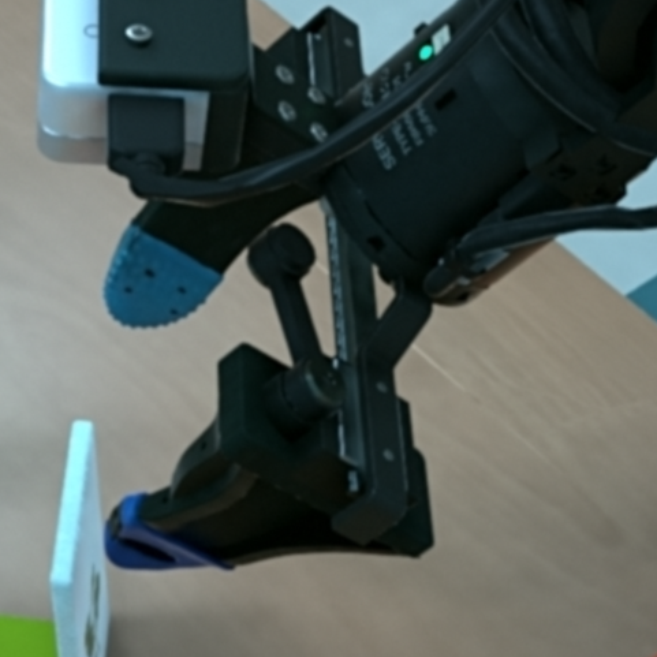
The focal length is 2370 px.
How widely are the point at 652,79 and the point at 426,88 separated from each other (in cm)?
6.2

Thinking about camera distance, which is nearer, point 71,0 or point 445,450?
point 71,0

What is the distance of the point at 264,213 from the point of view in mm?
636

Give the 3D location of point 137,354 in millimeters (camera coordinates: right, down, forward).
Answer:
(-66, 9, 819)

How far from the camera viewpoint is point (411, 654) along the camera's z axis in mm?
741

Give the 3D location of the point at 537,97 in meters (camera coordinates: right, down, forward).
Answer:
(0.045, -0.050, 0.514)

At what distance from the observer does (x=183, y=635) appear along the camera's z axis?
74.0 cm

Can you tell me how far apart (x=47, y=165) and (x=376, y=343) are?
36.4 cm

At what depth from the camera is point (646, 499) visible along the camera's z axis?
789 millimetres

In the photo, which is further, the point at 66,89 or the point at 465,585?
the point at 465,585

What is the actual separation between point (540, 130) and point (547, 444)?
0.989 ft

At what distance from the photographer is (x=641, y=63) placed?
50.5cm

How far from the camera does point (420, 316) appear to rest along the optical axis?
54.3 centimetres

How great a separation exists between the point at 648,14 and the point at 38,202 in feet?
1.361

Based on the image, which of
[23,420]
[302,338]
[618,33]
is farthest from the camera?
[23,420]

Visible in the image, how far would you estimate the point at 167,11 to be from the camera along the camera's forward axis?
518mm

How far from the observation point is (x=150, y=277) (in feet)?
2.088

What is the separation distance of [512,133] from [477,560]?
0.276m

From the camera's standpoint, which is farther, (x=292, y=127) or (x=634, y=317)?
(x=634, y=317)

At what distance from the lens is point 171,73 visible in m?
0.505

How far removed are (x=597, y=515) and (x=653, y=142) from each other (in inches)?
11.64

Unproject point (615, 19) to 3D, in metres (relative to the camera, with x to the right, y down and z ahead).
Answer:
(0.059, -0.064, 0.491)

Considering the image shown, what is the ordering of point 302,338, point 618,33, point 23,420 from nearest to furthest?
point 618,33
point 302,338
point 23,420
